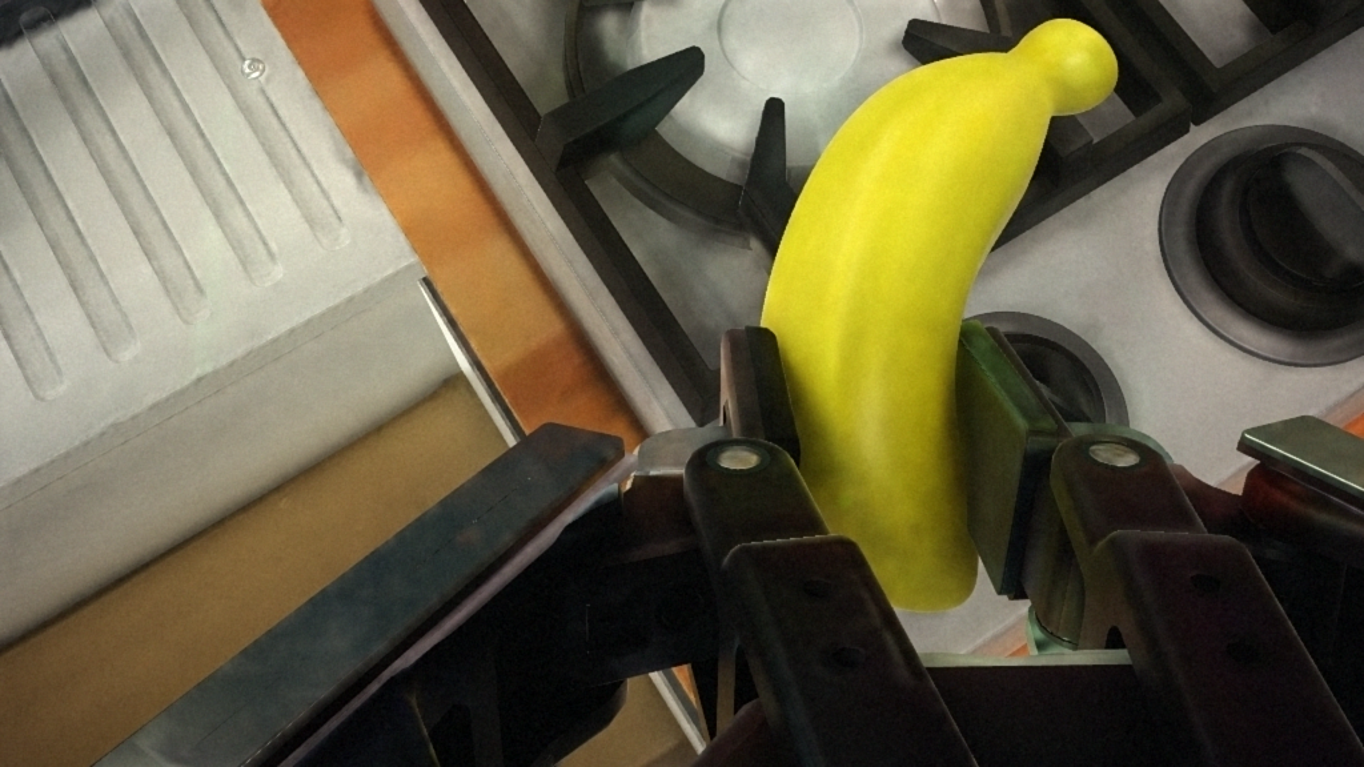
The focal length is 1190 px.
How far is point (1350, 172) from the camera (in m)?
0.265
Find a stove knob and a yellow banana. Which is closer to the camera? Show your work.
Stove knob: pixel (1275, 240), depth ≈ 25.9 cm
Yellow banana: pixel (889, 274), depth ≈ 15.5 cm
Comparison: 15.5 < 25.9
Answer: yellow banana
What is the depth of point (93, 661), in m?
0.349
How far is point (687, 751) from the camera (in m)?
0.325
